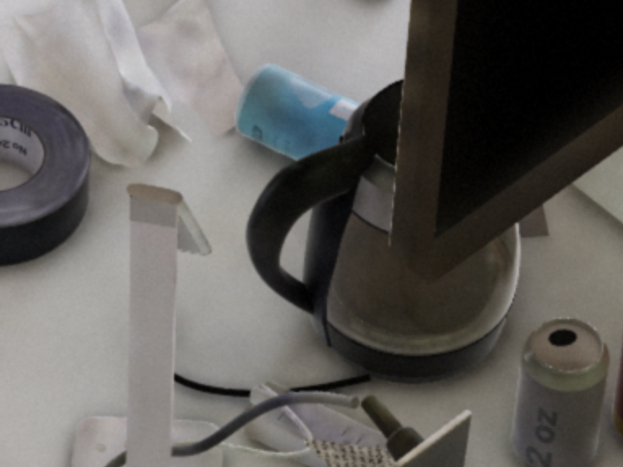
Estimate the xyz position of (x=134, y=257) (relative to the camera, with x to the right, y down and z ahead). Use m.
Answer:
(-0.123, 0.017, 3.077)

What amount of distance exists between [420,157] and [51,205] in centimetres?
73.3

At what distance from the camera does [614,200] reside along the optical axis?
11.565 ft

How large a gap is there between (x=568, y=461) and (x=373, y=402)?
0.294 meters

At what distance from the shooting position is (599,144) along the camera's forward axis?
2959 millimetres

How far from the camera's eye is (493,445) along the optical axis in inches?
133.84

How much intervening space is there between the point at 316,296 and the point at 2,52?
0.404m

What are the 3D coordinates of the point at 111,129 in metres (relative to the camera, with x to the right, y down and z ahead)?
(-0.162, -0.084, 3.596)

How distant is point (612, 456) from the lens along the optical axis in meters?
3.397

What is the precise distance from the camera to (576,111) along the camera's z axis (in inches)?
115.44

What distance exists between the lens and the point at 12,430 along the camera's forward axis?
3.388m

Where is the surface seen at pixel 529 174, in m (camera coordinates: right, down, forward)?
(0.144, -0.039, 2.938)

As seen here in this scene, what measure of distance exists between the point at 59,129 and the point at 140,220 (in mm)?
493

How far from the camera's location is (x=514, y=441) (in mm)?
3378

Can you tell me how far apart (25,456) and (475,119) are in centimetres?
67.2

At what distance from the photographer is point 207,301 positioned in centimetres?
348.3

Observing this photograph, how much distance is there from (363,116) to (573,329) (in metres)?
0.224

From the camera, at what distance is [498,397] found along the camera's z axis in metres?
3.431
